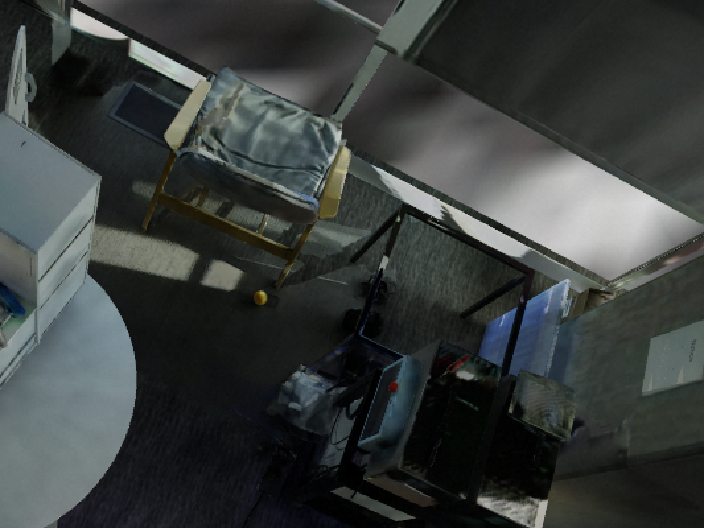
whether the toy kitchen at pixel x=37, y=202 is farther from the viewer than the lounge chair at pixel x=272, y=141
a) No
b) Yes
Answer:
a
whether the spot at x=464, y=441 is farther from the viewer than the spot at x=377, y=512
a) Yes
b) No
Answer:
b
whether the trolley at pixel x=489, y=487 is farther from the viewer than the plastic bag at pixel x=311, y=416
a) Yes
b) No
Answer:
b
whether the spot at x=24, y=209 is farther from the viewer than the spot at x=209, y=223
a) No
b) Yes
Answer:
a
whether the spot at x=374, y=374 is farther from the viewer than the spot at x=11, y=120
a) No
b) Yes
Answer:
b
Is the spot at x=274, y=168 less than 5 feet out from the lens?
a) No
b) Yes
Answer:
a
